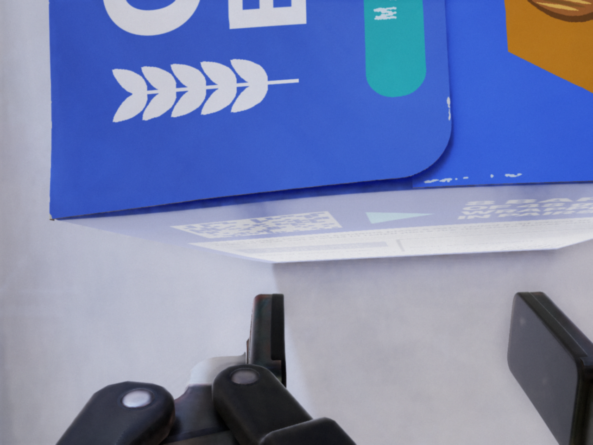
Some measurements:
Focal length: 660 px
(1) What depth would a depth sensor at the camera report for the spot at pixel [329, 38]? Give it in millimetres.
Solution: 88 mm
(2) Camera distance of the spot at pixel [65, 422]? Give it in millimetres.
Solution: 231 mm
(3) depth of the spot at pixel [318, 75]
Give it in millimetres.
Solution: 87 mm
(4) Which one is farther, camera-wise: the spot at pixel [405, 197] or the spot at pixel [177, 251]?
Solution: The spot at pixel [177, 251]
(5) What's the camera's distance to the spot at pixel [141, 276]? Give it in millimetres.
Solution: 231 mm
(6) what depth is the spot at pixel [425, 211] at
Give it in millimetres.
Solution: 104 mm
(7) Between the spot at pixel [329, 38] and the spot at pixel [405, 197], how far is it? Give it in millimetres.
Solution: 23 mm
